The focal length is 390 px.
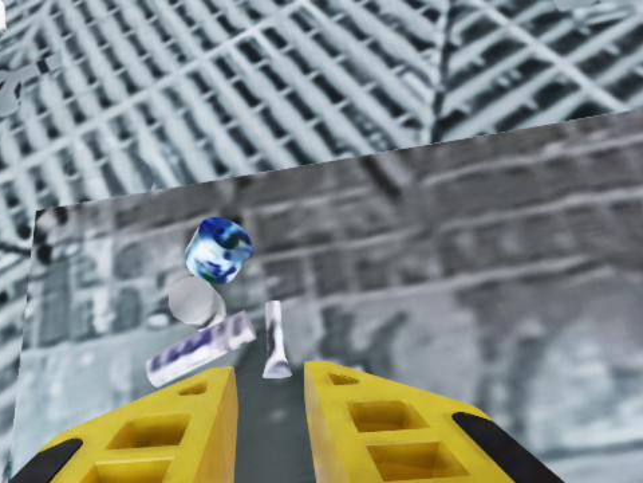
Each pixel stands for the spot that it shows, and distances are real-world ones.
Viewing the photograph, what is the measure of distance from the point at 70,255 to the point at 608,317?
175 mm

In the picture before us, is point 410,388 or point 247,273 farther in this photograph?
point 247,273

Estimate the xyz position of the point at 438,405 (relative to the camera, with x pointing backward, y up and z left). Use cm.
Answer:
(-6.7, -2.8, -1.9)

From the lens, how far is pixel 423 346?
0.386 feet

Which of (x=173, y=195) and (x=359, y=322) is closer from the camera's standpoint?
(x=359, y=322)

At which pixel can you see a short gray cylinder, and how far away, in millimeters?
(185, 295), 109 millimeters

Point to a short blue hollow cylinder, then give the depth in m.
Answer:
[206,248], 0.110 m

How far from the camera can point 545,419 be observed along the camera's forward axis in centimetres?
11.0

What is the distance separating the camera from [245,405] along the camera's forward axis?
0.371 feet

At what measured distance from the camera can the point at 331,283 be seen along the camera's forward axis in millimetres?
126

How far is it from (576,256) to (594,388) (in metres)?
0.037

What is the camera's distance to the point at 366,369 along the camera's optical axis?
116 millimetres

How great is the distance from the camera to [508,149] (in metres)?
0.141

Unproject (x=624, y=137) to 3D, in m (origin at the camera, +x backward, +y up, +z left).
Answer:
(-0.140, 0.035, -0.099)

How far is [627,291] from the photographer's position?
0.398 ft

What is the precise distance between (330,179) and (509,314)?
0.232ft

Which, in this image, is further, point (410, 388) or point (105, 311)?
point (105, 311)

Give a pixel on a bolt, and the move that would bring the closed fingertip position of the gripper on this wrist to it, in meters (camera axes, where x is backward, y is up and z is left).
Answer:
(273, 328), offset (-0.024, 0.008, 0.002)

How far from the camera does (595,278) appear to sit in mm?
123
